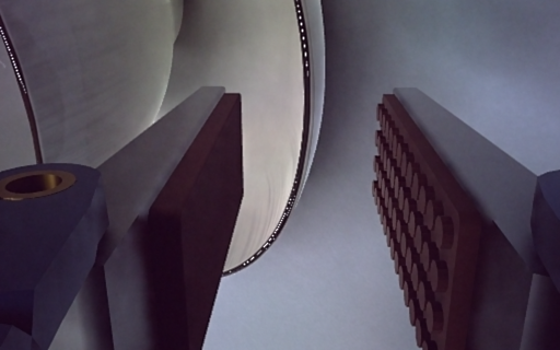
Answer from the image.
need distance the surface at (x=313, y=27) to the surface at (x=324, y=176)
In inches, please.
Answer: roughly 2.8 inches
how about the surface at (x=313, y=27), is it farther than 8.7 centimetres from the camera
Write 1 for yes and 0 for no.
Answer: 1
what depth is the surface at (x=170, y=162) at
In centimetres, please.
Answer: roughly 6.1 centimetres
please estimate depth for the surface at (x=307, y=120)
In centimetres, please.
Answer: roughly 12.3 centimetres
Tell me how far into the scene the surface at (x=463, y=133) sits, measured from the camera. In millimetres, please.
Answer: roughly 72 millimetres
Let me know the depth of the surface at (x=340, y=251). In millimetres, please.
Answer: roughly 191 millimetres
